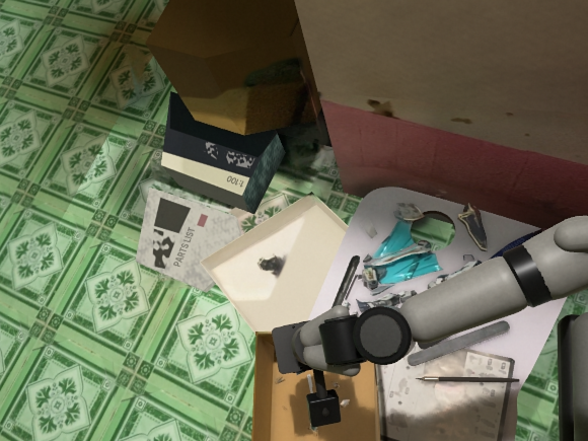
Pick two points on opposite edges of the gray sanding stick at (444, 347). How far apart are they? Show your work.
Physical size ~ 18.4 cm
Opposite edges: (407, 362), (508, 324)
Apparent size = sqrt((508 - 407)**2 + (362 - 324)**2) = 108 px
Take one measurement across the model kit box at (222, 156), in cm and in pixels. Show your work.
Physical size ~ 31.5 cm
Opposite edges: (165, 135), (274, 175)
Apparent size = sqrt((274 - 165)**2 + (175 - 135)**2) = 116 px
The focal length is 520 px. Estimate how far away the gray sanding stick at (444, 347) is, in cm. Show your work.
Distance from the camera = focal length * physical size / apparent size = 520 * 18.4 / 108 = 88.6 cm
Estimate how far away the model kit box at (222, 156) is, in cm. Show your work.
Distance from the camera = focal length * physical size / apparent size = 520 * 31.5 / 116 = 141.2 cm
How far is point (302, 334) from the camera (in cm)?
67.8
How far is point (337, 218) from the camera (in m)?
1.282
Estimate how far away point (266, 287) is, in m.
1.326
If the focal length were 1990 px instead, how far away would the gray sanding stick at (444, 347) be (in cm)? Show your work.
Distance from the camera = focal length * physical size / apparent size = 1990 * 18.4 / 108 = 339.0 cm
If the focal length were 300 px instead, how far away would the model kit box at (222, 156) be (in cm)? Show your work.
Distance from the camera = focal length * physical size / apparent size = 300 * 31.5 / 116 = 81.5 cm
